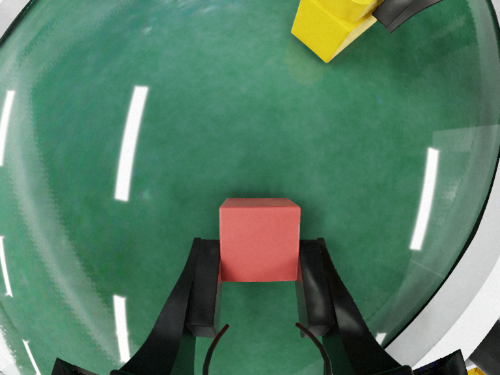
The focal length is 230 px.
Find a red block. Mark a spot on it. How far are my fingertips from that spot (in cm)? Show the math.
Where the fingertips would meet: at (258, 250), depth ≈ 11.3 cm
Red block: at (264, 239), depth ≈ 10.0 cm
Forward = object depth - fingertip depth = 10.0 - 11.3 = -1.3 cm
Right of the fingertips ≈ 0.2 cm
Down from the fingertips ≈ -0.9 cm
Total distance = √(forward² + right² + down²) = √((-1.3)² + 0.2² + (-0.9)²) = 1.6 cm
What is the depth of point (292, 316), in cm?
14.0
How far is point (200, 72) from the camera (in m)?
0.13
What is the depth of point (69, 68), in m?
0.13
